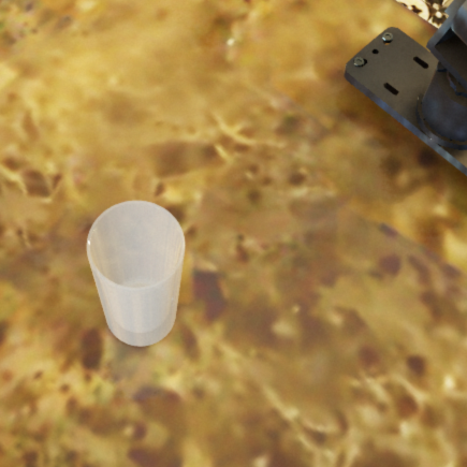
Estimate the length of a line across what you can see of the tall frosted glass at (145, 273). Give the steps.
True size ≈ 6.0 cm
Edges: (92, 273), (181, 273)
Size in the image = 181 - 92 = 89 px
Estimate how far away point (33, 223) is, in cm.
80.8
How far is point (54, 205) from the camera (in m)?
0.82
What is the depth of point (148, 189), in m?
0.82
